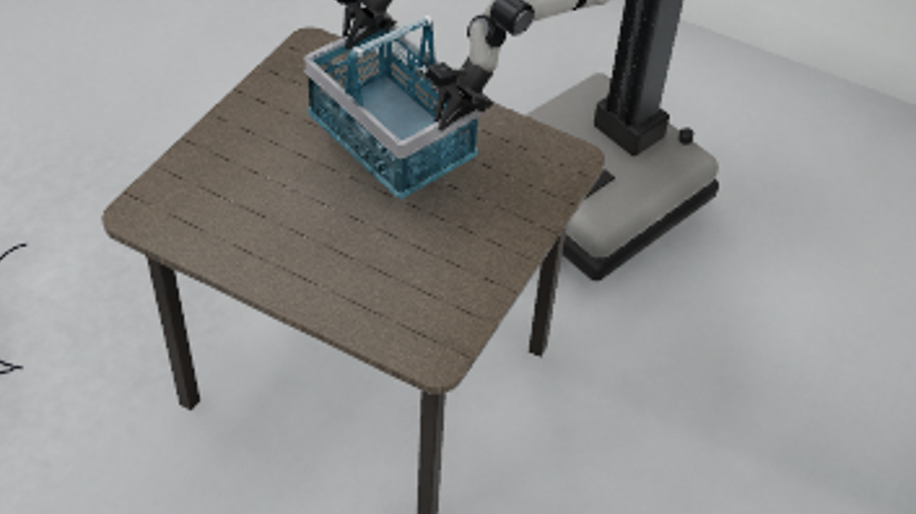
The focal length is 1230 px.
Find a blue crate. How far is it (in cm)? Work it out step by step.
Location: (408, 131)
Opposite edges: (357, 44), (432, 181)
Span in pixels = sqrt((432 - 357)^2 + (181 - 44)^2) = 156 px
Real span ≈ 30.8 cm
Distance = focal length * real span / span in pixels = 1230 * 30.8 / 156 = 242.8 cm
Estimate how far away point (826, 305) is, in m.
3.220
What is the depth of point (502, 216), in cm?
240.4
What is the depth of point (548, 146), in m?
2.551
